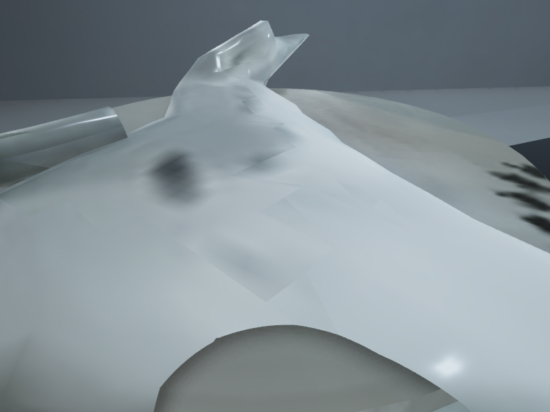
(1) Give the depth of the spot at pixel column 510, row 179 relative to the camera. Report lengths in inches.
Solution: 1.7 inches
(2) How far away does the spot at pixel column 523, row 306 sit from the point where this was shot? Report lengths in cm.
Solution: 1.9 centimeters
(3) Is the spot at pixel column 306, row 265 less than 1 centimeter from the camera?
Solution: no
